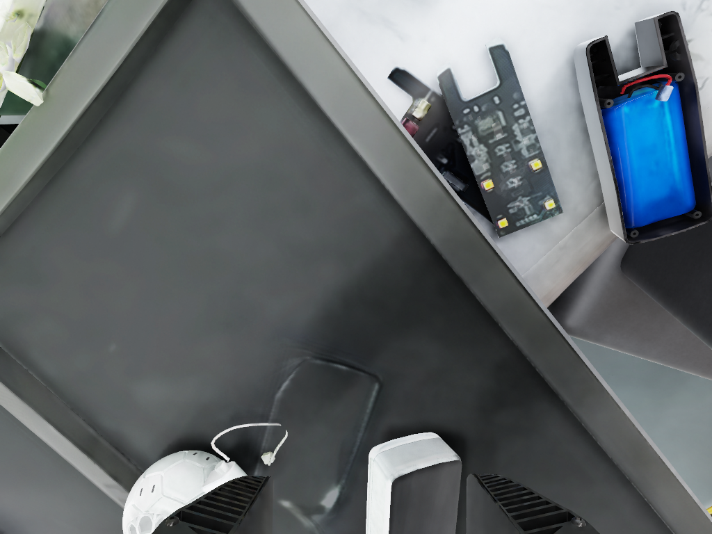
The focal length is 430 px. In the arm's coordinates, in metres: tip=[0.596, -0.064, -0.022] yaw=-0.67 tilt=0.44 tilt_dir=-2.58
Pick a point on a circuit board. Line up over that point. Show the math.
Circuit board: at (516, 155)
Spot straight below the gripper: (383, 394)
Gap right in the image ≈ 0.067 m
Gap up in the image ≈ 0.123 m
Image right, in the arm's axes = (cos(yaw), sin(yaw)) = (cos(-0.67), sin(-0.67)) = (0.784, -0.621)
Image up, in the arm's axes = (-sin(yaw), cos(yaw)) = (0.621, 0.784)
Move = gap right · image right + gap up · image up = 0.067 · (0.784, -0.621) + 0.123 · (0.621, 0.784) = (0.129, 0.055) m
Target = tip + move = (0.596, -0.064) + (0.129, 0.055) = (0.725, -0.009) m
Length of the move = √(0.129² + 0.055²) = 0.140 m
Lined up to begin with (within 0.02 m)? 0.140 ≥ 0.02, so no
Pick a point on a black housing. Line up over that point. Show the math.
Black housing: at (628, 131)
Spot straight below the gripper: (383, 394)
Gap right in the image ≈ 0.117 m
Gap up in the image ≈ 0.137 m
Image right, in the arm's axes = (cos(yaw), sin(yaw)) = (cos(-0.67), sin(-0.67)) = (0.784, -0.621)
Image up, in the arm's axes = (-sin(yaw), cos(yaw)) = (0.621, 0.784)
Move = gap right · image right + gap up · image up = 0.117 · (0.784, -0.621) + 0.137 · (0.621, 0.784) = (0.177, 0.035) m
Target = tip + move = (0.596, -0.064) + (0.177, 0.035) = (0.773, -0.029) m
Length of the move = √(0.177² + 0.035²) = 0.180 m
Lined up to begin with (within 0.02 m)? 0.180 ≥ 0.02, so no
